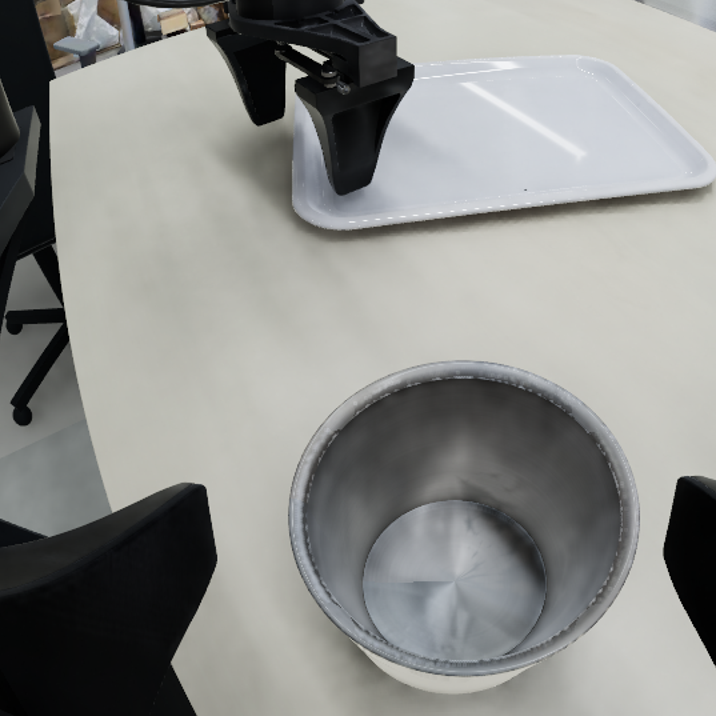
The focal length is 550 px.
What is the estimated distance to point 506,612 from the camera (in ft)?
0.487

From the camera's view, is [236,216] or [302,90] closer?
[302,90]

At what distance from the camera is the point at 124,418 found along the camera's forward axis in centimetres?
22.1

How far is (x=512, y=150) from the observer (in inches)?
12.30

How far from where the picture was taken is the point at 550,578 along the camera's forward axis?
15.0cm

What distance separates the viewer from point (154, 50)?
0.506 meters

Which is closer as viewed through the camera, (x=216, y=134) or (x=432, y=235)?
(x=432, y=235)

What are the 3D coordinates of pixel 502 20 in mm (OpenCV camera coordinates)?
(144, -346, 477)

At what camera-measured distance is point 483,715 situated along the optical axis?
0.141m

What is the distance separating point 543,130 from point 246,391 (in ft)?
0.836

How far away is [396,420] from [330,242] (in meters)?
0.162

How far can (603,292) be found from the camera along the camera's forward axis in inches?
9.32

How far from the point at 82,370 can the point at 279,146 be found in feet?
0.643

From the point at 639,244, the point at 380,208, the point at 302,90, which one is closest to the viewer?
the point at 302,90

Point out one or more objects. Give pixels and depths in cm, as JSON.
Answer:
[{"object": "silver metal cup", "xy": [535, 503], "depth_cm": 15.1}]

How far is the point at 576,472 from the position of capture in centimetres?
12.4

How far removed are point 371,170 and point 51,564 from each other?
0.251m

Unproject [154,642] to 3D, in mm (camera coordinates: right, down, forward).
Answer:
(-38, 53, 88)
